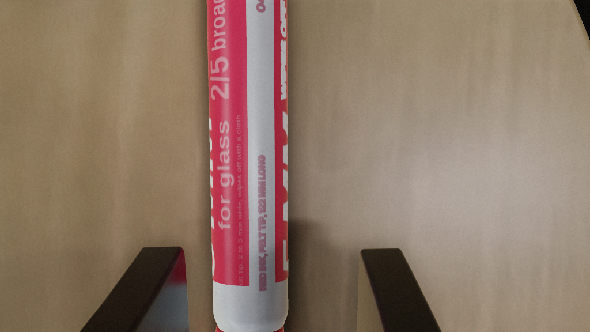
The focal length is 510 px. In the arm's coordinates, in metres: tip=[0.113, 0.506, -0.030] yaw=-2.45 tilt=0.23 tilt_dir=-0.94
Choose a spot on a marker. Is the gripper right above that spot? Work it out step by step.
Marker: at (248, 280)
Where the gripper would land: (275, 284)
Offset right in the image ≈ -0.005 m
Offset up in the image ≈ 0.002 m
Image right, in the arm's axes = (cos(yaw), sin(yaw)) = (cos(-2.45), sin(-2.45)) = (-0.770, -0.638)
Image up, in the arm's axes = (-sin(yaw), cos(yaw)) = (0.638, -0.770)
Move = offset right × image right + offset up × image up = -0.005 × (-0.770, -0.638) + 0.002 × (0.638, -0.770) = (0.005, 0.002) m
Target = tip + move = (0.113, 0.506) + (0.005, 0.002) = (0.118, 0.508) m
Length of the move = √(0.005² + 0.002²) = 0.005 m
Lined up (within 0.02 m)? 0.005 < 0.02, so yes
